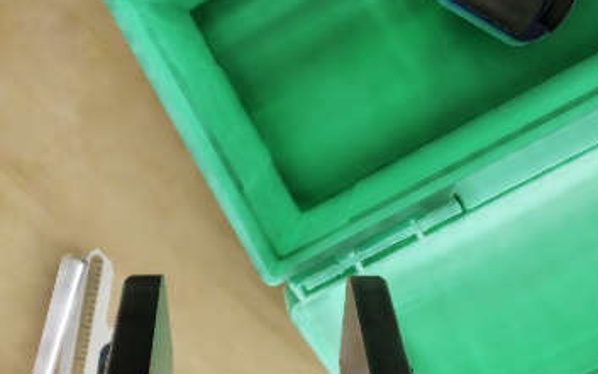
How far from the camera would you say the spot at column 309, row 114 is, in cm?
~22.1 centimeters.

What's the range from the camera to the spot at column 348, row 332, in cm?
~12.6 centimeters.

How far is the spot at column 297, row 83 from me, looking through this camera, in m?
~0.220 meters.

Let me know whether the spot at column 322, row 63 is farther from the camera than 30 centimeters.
Nope.

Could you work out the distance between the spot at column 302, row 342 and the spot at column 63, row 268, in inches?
~3.0 inches.

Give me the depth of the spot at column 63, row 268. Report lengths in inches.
~8.9 inches.

